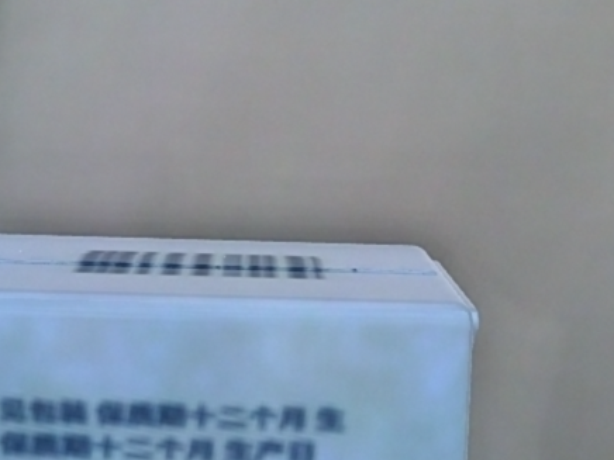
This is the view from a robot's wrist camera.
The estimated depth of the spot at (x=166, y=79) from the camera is 0.162 meters.
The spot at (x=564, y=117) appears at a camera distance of 0.165 meters.
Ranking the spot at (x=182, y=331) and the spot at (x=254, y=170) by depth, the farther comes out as the spot at (x=254, y=170).
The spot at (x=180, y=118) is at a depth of 0.163 meters.
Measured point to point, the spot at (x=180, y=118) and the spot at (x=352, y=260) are 0.034 meters apart.
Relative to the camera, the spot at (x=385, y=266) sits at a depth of 0.147 meters.
